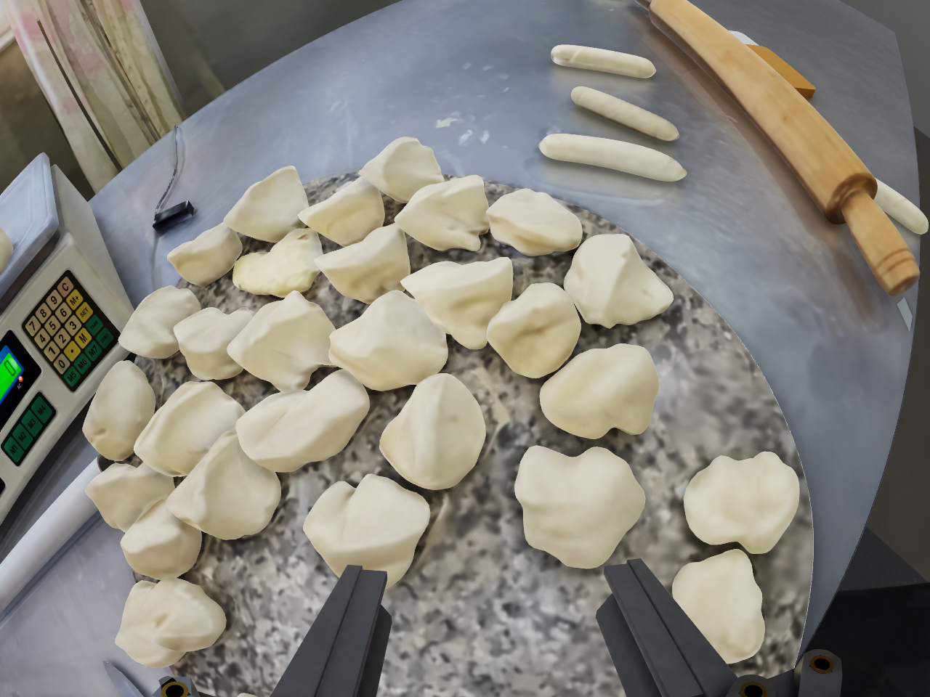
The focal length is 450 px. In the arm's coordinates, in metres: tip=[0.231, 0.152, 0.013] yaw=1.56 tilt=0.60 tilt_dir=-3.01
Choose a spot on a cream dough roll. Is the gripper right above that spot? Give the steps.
Cream dough roll: pixel (596, 102)
Going straight down, the gripper lands at: (499, 579)
Gap right in the image ≈ 0.102 m
Gap up in the image ≈ 0.367 m
Image right, in the arm's axes = (cos(yaw), sin(yaw)) = (cos(1.56), sin(1.56)) = (0.011, 1.000)
Image up, in the arm's axes = (-sin(yaw), cos(yaw)) = (-1.000, 0.011)
Move = gap right × image right + gap up × image up = 0.102 × (0.011, 1.000) + 0.367 × (-1.000, 0.011) = (-0.366, 0.106) m
Target = tip + move = (0.231, 0.152) + (-0.366, 0.106) = (-0.135, 0.258) m
Length of the move = √((-0.366)² + 0.106²) = 0.381 m
Lined up (within 0.02 m)? 0.381 ≥ 0.02, so no
